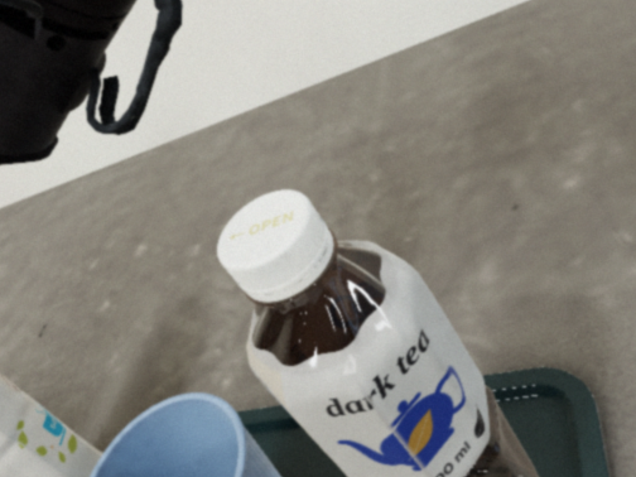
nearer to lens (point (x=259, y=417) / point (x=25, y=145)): Point (x=25, y=145)
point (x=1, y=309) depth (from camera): 70.4 centimeters
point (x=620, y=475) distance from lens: 30.1 centimeters
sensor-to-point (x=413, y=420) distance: 19.9 centimeters
